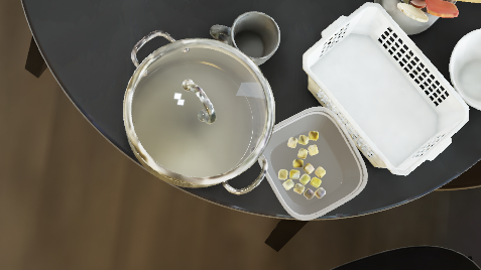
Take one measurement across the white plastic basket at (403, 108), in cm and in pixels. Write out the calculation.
Physical size ≈ 30.1 cm
Edge pixels: (327, 27), (437, 155)
Size in the image = √((437 − 327)² + (155 − 27)²) = 169 px
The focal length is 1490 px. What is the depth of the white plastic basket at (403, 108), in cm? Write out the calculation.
Distance from the camera = focal length × physical size / size in the image = 1490 × 30.1 / 169 = 265.4 cm
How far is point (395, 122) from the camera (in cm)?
276.8
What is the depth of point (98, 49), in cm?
267.1
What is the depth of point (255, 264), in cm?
340.9
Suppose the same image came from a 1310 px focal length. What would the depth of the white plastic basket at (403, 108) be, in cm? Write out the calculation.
Distance from the camera = focal length × physical size / size in the image = 1310 × 30.1 / 169 = 233.3 cm
